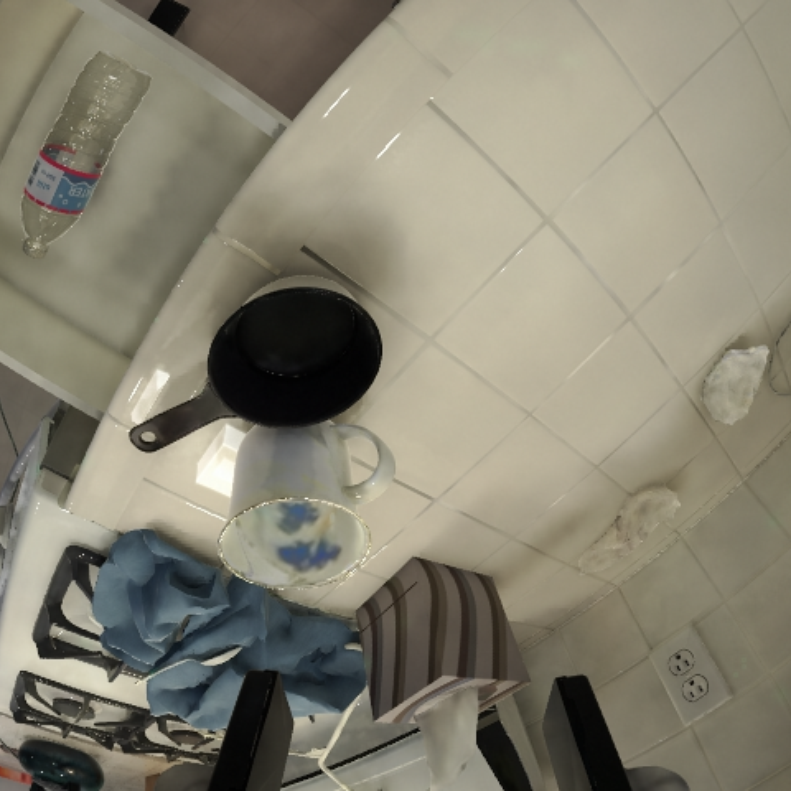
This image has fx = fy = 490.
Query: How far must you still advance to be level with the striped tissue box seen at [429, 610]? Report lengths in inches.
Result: 10.2 in
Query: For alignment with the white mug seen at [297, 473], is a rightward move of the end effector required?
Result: No
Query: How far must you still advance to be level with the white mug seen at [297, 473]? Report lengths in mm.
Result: 165 mm
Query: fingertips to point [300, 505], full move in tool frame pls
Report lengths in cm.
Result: 8.6 cm to the left; 8.5 cm down; 23.0 cm forward
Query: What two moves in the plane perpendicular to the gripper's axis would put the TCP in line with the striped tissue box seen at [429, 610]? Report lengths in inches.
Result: 0.3 in to the right; 8.3 in down
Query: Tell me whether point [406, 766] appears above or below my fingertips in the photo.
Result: Below
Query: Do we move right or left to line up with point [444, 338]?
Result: Right
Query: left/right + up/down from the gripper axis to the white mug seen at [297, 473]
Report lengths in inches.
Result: 2.6 in to the left; 1.0 in down
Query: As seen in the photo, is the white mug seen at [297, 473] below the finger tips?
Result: No
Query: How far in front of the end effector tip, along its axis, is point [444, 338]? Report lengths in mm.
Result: 251 mm
